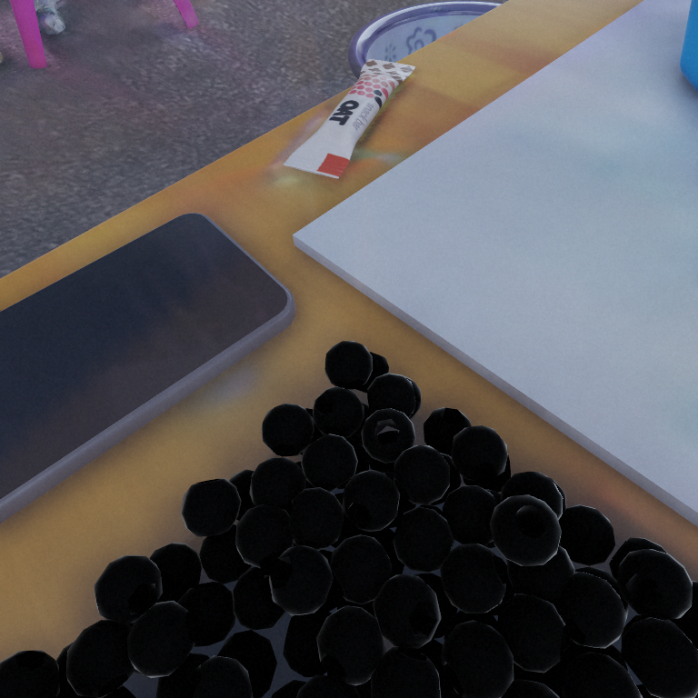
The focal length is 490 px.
> nearer the camera? point (x=170, y=584) or point (x=82, y=664)
Closer: point (x=82, y=664)
> the black faceted ball at (x=520, y=551) vs point (x=458, y=465), which is further away
The farther one is point (x=458, y=465).
> What depth would a depth sensor at the camera report for point (x=586, y=611) in inches?
Around 3.9 in.
> i need the depth for point (x=370, y=606)
In inches, please.
It's about 4.4 in away.
